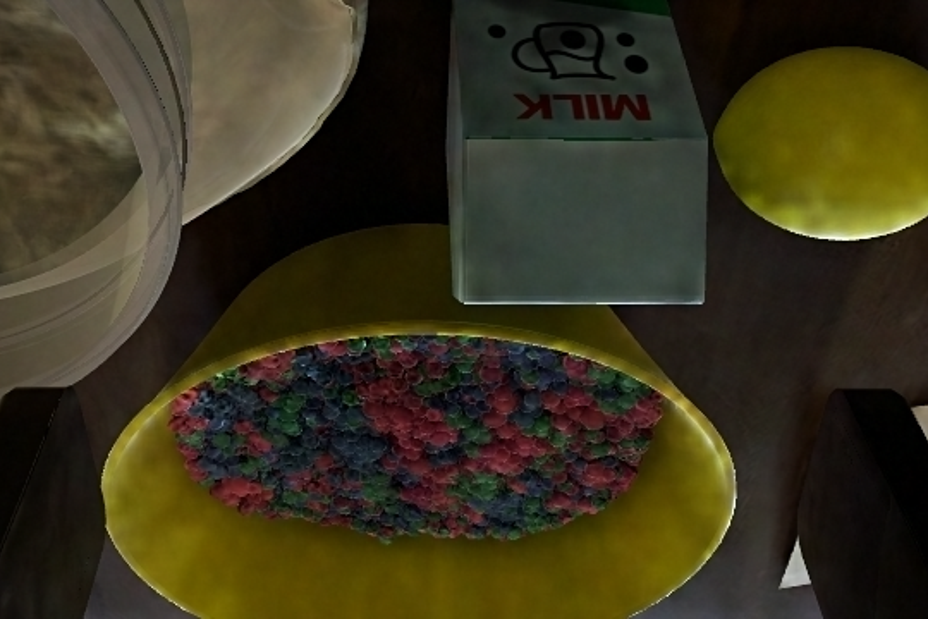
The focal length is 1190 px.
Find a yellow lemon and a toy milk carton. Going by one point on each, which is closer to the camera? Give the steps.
Yellow lemon: pixel (803, 172), depth ≈ 26.9 cm
Toy milk carton: pixel (526, 159), depth ≈ 24.3 cm
Depths: 24.3 < 26.9
Closer: toy milk carton
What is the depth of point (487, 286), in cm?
24.6
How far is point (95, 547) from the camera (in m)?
0.12
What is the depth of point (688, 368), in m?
0.39
